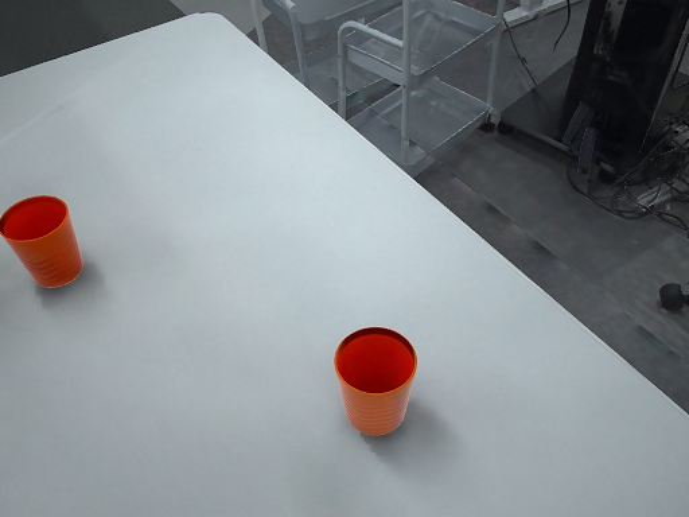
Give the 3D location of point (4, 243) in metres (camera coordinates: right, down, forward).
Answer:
(-0.386, -0.018, 0.798)

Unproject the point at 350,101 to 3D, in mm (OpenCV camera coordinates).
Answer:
(18, -456, 2046)

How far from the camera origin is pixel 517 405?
0.634 metres

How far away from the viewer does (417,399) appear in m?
0.642

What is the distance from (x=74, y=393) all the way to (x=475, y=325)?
38.9cm

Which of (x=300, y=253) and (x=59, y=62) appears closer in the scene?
(x=300, y=253)

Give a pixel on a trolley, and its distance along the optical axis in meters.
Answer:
(419,41), 1.831 meters

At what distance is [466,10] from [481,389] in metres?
1.454

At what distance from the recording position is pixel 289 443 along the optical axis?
0.615 meters

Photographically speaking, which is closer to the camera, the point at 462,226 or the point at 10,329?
the point at 10,329

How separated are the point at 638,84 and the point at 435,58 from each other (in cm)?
49.5

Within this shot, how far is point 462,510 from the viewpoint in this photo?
569 mm

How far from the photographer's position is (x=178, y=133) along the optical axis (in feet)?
3.052

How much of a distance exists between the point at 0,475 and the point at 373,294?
0.379 metres

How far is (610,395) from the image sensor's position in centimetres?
63.9

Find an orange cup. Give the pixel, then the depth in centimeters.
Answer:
(46, 255), 70.8 centimeters

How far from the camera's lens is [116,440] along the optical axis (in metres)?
0.622

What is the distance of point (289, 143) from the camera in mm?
909

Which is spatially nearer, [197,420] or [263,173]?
[197,420]
